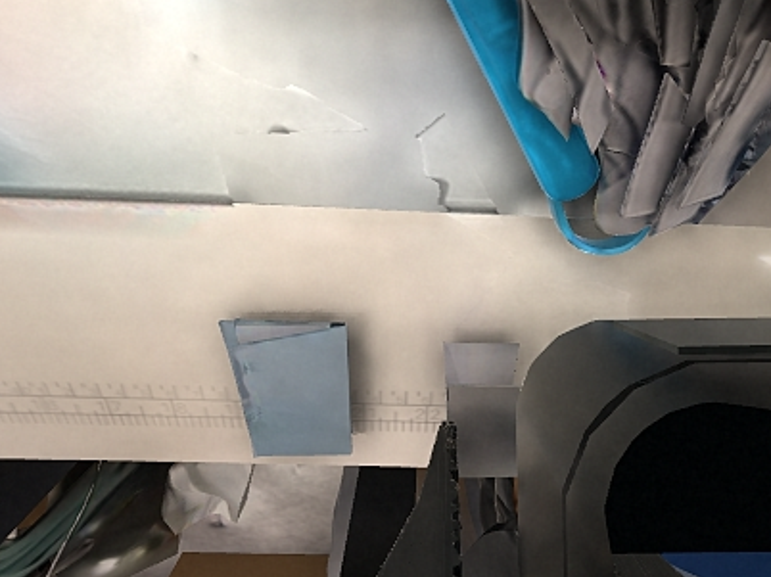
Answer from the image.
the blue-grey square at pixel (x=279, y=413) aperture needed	1.6 inches
